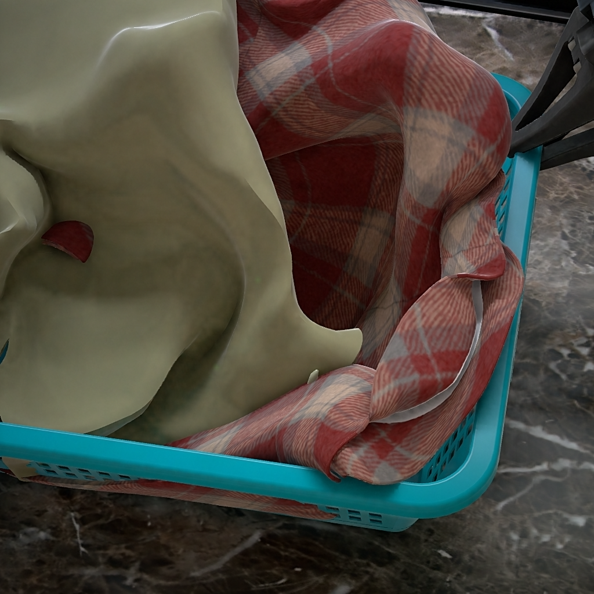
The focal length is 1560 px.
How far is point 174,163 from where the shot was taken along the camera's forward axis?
0.75m

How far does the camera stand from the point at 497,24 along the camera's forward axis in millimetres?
996

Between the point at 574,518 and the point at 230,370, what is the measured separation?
190 mm

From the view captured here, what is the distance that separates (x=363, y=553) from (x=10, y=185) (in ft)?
0.83

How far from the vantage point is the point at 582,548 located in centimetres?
77.3

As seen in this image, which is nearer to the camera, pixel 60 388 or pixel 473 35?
pixel 60 388

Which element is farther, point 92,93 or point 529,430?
point 529,430

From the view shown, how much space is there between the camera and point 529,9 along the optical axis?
1.00 m

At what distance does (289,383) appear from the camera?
2.422ft

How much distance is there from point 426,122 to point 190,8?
13.6 cm

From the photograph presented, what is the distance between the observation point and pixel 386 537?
0.78 metres

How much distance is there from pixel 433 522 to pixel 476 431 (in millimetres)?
107

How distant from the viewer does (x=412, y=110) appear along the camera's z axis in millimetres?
729

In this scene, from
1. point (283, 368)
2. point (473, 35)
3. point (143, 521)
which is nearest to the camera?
point (283, 368)

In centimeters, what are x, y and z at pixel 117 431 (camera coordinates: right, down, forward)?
(-9.1, 6.9, 79.4)

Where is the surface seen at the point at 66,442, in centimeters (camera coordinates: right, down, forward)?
(-10.4, 6.6, 70.1)

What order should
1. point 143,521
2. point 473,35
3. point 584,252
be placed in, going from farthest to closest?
1. point 473,35
2. point 584,252
3. point 143,521

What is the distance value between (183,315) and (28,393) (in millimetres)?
84

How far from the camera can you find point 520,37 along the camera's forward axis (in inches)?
38.87

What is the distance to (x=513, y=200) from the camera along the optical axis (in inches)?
30.38

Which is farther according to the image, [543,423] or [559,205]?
[559,205]

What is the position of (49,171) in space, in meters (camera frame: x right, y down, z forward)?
(-0.127, -0.064, 0.800)

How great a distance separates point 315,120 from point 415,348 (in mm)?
152
